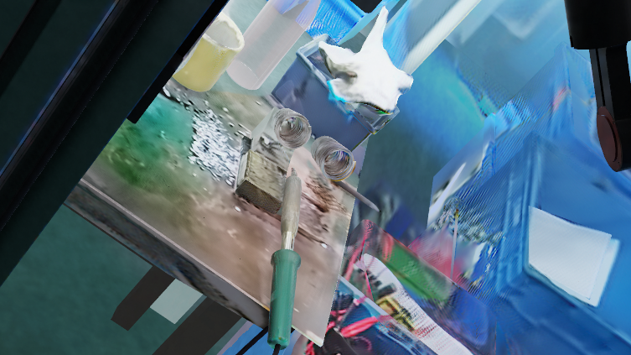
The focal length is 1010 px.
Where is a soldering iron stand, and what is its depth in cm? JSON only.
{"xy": [251, 182], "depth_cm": 111.4}
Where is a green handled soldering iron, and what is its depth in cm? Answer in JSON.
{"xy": [286, 272], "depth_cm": 103.4}
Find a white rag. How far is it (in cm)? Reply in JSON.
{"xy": [382, 87], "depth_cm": 125.3}
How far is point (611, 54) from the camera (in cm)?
85.2
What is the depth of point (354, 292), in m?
1.477
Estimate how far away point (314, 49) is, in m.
1.319
